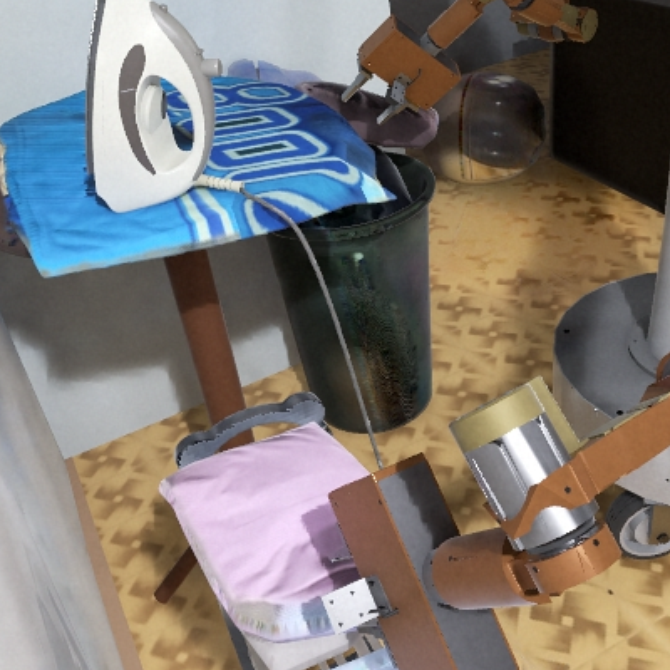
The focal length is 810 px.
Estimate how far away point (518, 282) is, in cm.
235.5
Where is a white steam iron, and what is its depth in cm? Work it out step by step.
Pixel: (144, 54)
Edge pixels: (85, 101), (210, 80)
Size in pixels = √((210 - 85)² + (101 - 80)²) = 127 px
True size ≈ 13.9 cm
Depth = focal length × true size / size in pixels = 810 × 13.9 / 127 = 88.7 cm
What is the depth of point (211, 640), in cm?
149.2
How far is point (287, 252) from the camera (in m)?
1.659
